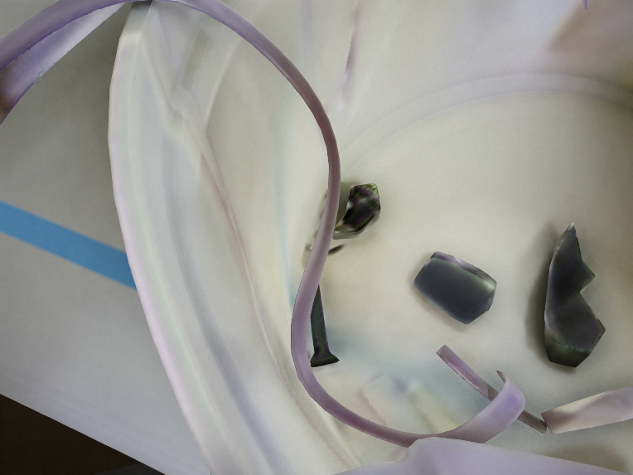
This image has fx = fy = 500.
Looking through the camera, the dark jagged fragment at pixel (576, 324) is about 5 in away.
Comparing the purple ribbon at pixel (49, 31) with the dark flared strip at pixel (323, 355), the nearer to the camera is the purple ribbon.
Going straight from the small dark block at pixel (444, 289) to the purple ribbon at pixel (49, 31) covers 4 in.
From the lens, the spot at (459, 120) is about 6 in away.
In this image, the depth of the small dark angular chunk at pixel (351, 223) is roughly 5 in.
